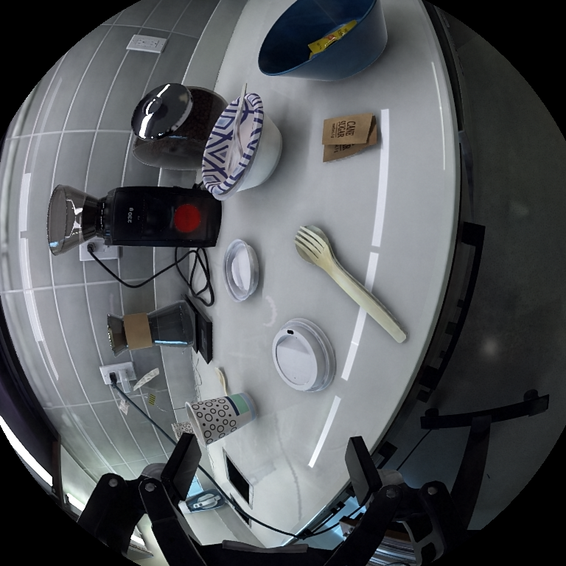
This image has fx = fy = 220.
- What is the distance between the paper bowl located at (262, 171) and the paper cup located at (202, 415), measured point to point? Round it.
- Roughly 37 cm
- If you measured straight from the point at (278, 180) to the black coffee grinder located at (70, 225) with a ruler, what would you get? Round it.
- Roughly 35 cm
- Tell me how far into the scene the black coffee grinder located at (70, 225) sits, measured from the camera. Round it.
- Roughly 23 cm
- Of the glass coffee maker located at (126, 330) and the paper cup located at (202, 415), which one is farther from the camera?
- The glass coffee maker
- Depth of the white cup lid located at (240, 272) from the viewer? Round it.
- Roughly 34 cm
